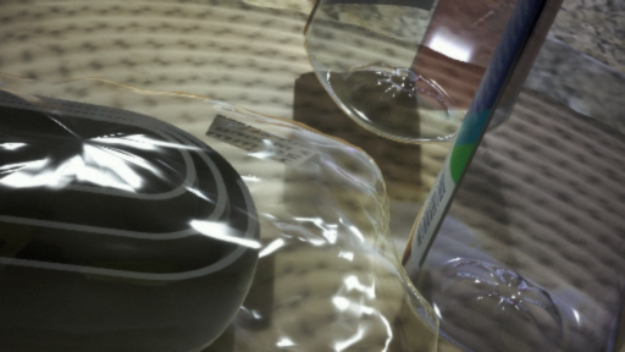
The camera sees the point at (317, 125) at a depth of 428 mm.
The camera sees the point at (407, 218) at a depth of 402 mm.
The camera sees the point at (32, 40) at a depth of 415 mm.
